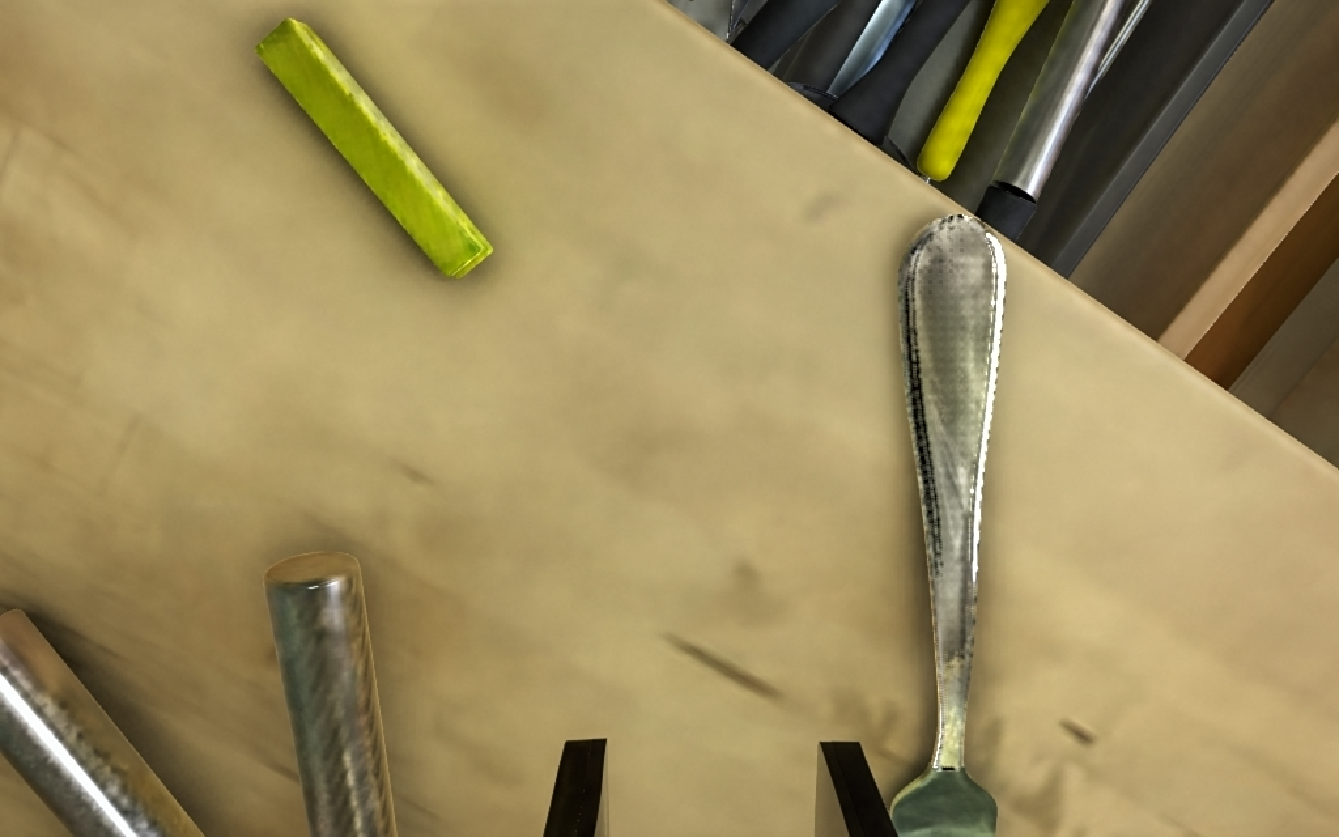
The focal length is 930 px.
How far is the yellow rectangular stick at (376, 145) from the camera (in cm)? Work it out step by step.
Physical size ≈ 1.2 cm
Edges: (352, 166), (395, 129)
Size in pixels = sqrt((395 - 352)^2 + (166 - 129)^2) = 57 px
Distance from the camera = focal length * physical size / size in pixels = 930 * 1.2 / 57 = 19.6 cm
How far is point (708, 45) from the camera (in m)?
0.185
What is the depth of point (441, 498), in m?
0.217
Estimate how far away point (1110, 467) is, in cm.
20.9
